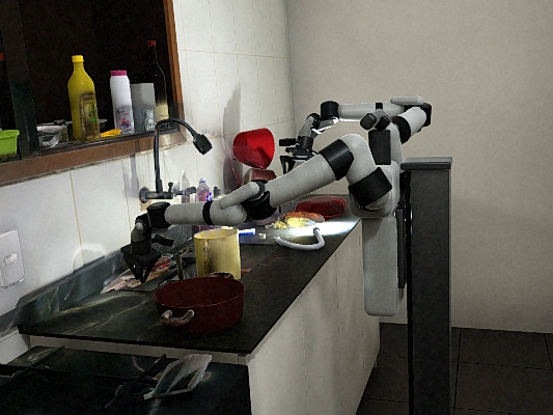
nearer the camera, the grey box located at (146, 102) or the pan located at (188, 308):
the pan
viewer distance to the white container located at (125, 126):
2.0 m
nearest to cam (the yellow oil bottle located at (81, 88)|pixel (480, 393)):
the yellow oil bottle located at (81, 88)
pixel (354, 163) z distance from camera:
1.4 m
